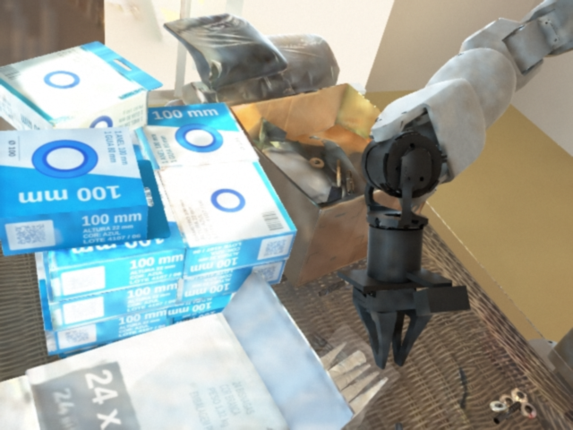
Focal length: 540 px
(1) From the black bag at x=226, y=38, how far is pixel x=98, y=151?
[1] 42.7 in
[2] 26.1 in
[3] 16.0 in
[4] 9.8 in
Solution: 3
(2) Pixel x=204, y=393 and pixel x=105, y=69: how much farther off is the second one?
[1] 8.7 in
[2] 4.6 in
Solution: 2
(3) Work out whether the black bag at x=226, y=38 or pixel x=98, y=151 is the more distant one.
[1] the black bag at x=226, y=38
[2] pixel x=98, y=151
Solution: 1
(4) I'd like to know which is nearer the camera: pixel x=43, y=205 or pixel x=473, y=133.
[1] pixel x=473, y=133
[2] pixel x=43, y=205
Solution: 2
